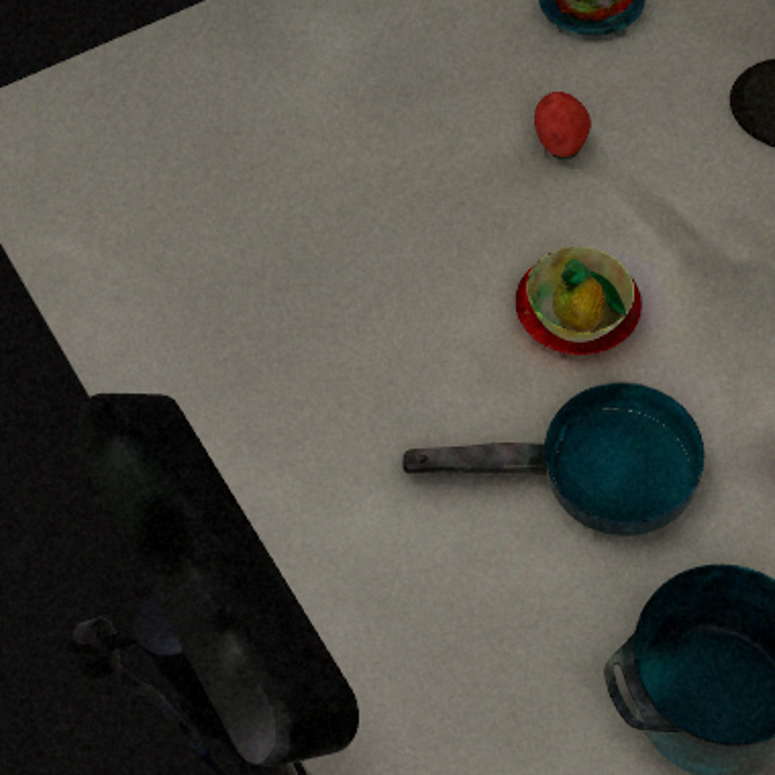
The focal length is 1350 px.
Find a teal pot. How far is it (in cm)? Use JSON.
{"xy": [753, 641], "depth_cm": 89.6}
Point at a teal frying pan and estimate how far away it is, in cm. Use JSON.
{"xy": [623, 449], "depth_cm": 98.6}
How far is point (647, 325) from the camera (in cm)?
105.6
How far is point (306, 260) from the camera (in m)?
1.10
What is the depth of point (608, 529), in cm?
93.1
